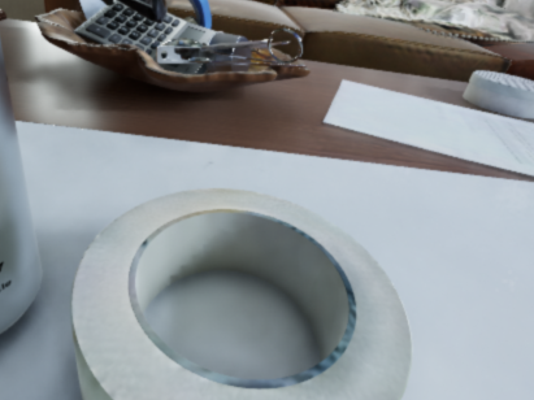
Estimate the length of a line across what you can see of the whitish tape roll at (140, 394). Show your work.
Actual size ≈ 10.4 cm
Opposite edges: (73, 340), (411, 340)
Apparent size = 411 − 73 = 338 px
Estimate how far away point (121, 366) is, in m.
0.098
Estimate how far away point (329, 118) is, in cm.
39.7
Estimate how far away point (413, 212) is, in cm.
25.2
